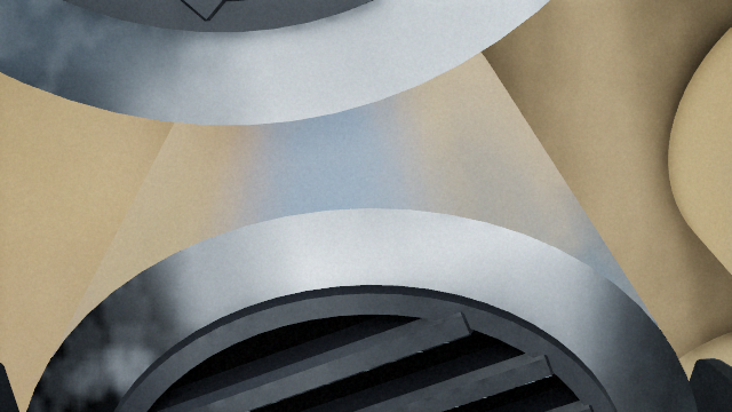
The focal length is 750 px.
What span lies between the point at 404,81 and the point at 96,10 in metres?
0.027

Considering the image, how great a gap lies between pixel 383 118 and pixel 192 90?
0.113ft

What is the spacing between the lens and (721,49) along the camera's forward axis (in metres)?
0.176

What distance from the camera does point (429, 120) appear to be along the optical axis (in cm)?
9.9

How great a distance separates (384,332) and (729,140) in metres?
0.116

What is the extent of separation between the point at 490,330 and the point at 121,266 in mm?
41

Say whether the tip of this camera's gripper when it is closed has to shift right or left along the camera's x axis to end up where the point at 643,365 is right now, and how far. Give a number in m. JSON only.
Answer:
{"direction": "right", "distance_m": 0.033}

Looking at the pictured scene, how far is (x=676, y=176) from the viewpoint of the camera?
18.9 cm

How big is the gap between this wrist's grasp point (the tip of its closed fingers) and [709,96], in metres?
0.115

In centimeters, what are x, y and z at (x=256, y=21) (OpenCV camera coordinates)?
(-0.9, -1.6, 6.4)

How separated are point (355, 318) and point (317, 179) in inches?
0.63

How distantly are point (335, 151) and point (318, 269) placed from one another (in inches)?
0.65

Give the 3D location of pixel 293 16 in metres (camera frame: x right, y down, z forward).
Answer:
(-0.006, -0.016, 0.064)

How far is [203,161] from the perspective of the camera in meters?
0.097

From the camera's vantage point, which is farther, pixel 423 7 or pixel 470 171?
pixel 470 171

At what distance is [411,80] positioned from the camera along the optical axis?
0.069 m

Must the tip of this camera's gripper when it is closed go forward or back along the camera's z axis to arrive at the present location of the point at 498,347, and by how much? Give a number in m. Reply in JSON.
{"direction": "back", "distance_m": 0.026}

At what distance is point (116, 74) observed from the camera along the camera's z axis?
67mm

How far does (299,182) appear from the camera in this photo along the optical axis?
0.266 ft

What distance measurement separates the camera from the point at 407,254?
7.7 cm

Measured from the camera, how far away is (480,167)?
8.9 cm

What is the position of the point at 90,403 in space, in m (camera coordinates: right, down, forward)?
(-0.031, 0.022, 0.084)

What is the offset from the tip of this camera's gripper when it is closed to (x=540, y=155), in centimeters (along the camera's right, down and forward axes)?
(2.8, -3.5, 0.3)
